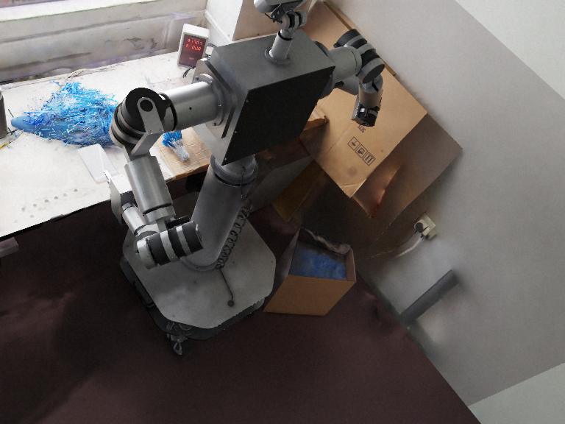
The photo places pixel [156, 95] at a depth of 1.18 m.
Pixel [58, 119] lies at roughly 1.73 m from the camera.
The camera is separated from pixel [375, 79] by 1.73 m.
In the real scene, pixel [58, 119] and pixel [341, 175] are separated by 1.18 m, point to point.
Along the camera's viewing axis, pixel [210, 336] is 2.11 m out.
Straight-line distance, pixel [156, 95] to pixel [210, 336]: 1.21 m.
